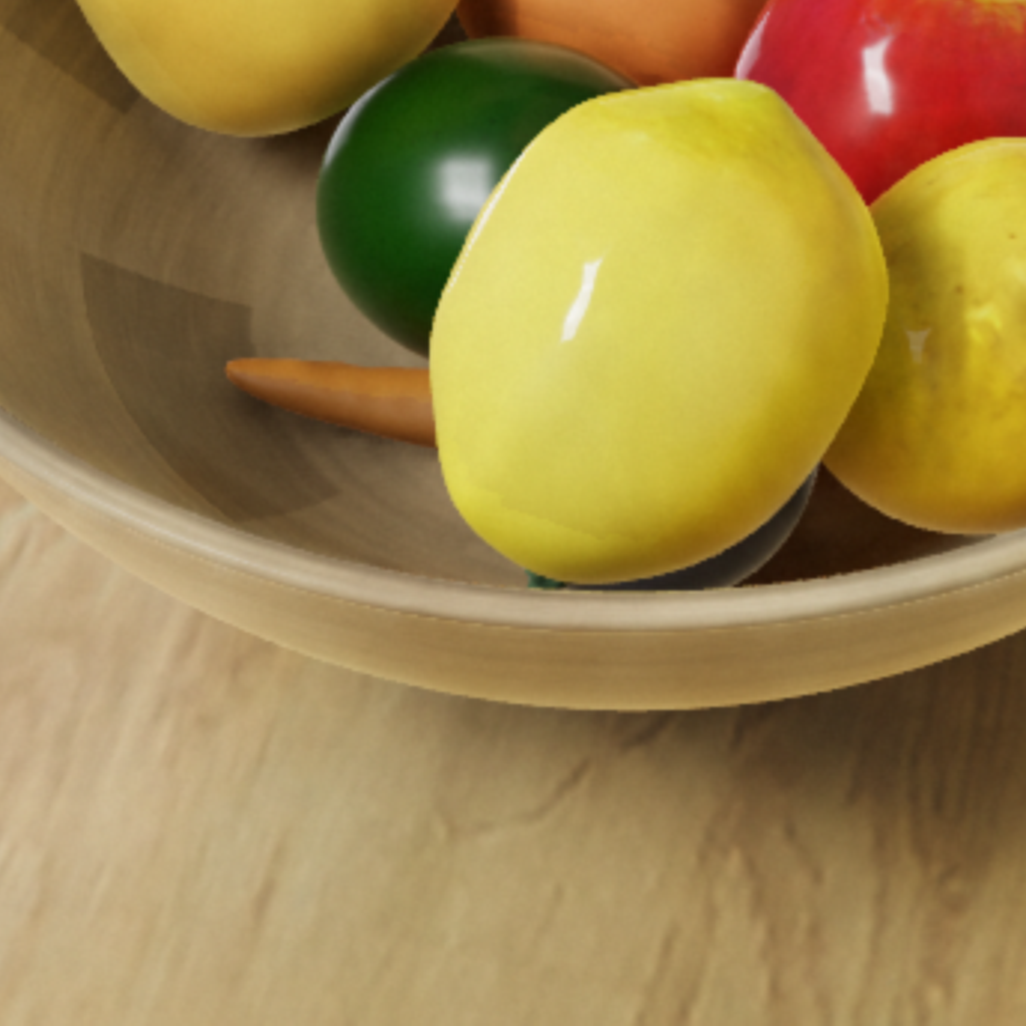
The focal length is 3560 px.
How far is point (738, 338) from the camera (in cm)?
54.6
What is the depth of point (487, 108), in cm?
65.6
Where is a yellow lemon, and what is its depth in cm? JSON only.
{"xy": [592, 308], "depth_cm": 54.5}
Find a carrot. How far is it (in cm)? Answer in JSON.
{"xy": [335, 392], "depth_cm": 67.1}
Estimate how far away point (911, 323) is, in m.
0.582
